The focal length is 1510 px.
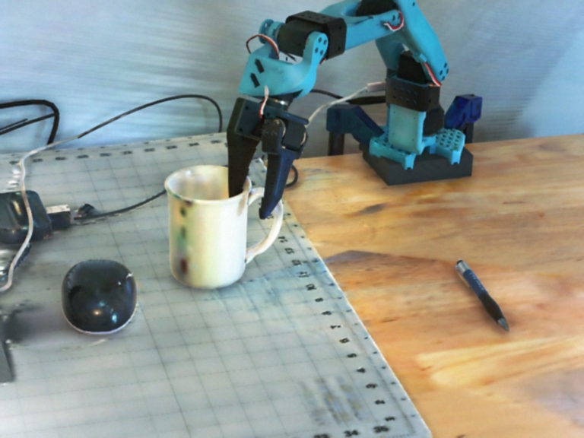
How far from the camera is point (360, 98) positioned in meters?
1.712

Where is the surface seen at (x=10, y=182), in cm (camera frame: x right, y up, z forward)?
(-30.3, 4.0, 162.7)

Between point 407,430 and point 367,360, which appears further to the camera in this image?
point 367,360

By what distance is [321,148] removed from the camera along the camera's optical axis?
1.831m

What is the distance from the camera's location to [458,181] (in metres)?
1.669

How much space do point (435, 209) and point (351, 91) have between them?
0.261 meters

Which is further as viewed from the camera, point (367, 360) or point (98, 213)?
point (98, 213)

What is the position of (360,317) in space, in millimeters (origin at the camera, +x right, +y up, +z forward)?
(64, -91, 1397)

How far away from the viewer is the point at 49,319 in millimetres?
1371

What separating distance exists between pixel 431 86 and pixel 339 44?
8.06 inches

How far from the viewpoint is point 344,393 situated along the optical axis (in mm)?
1277

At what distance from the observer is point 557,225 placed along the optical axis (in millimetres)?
1580

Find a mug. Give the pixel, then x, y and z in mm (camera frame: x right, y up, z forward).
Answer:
(198, 211), at (-86, 7, 1386)

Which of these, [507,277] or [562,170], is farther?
[562,170]

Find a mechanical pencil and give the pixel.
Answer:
[502, 322]

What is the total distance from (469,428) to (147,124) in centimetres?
66.2

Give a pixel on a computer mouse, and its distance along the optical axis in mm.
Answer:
(101, 289), 1352 mm

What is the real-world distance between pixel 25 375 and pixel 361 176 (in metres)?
0.522

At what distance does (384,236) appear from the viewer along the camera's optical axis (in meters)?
1.546

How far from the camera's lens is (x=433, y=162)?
5.441ft
